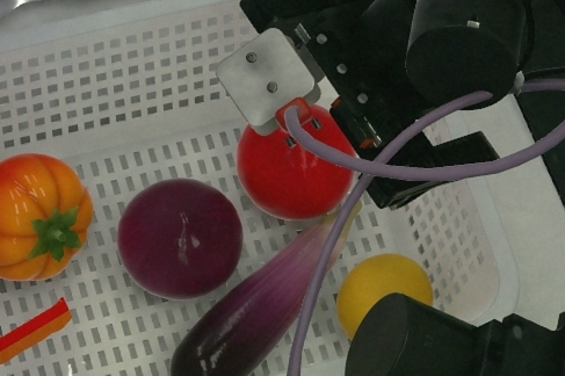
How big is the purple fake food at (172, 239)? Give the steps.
Physical size ≈ 7.8 cm
Edges: (117, 239), (243, 239)
Size in the image = 243 - 117 = 126 px
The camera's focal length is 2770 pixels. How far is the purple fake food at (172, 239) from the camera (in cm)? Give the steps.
Distance from the camera = focal length · physical size / size in the image = 2770 · 7.8 / 126 = 171.5 cm
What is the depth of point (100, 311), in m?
1.738
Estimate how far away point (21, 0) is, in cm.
182.5
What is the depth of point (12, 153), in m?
1.769
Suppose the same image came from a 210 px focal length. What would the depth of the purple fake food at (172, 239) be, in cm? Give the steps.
Distance from the camera = focal length · physical size / size in the image = 210 · 7.8 / 126 = 13.0 cm
